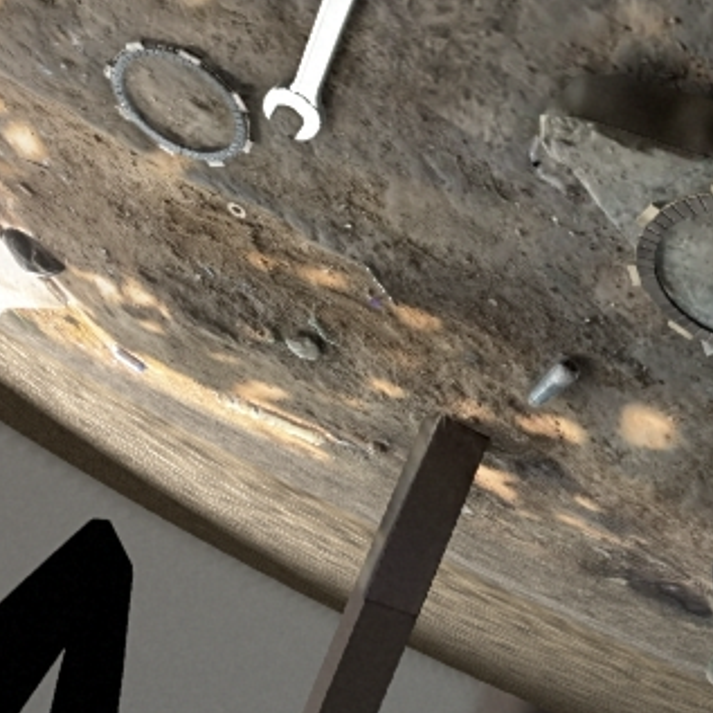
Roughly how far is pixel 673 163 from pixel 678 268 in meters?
0.068

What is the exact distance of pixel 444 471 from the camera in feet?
2.285

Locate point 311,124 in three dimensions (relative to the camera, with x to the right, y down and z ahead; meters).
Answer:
(-0.030, -0.148, 0.421)

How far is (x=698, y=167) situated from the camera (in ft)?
0.834

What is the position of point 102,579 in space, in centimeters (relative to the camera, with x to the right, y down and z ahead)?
(-4.0, 3.3, 9.7)

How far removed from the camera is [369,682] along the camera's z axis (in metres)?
0.641

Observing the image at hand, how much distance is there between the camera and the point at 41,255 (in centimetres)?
89.7

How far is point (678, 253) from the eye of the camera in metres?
0.301

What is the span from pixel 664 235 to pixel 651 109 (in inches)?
2.41

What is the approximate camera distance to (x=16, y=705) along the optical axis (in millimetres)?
70

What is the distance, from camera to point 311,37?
1.165 feet

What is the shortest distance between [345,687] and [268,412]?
0.461 metres

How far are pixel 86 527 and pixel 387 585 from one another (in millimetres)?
611

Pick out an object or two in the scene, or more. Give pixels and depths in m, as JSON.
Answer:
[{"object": "grey ring", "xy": [235, 104], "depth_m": 0.433}, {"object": "brown post", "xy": [356, 671], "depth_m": 0.645}, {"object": "grey flat stone slab", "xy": [612, 118], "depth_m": 0.272}, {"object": "silver open end wrench", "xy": [307, 93], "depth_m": 0.399}]

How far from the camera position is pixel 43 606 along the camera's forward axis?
0.259 ft
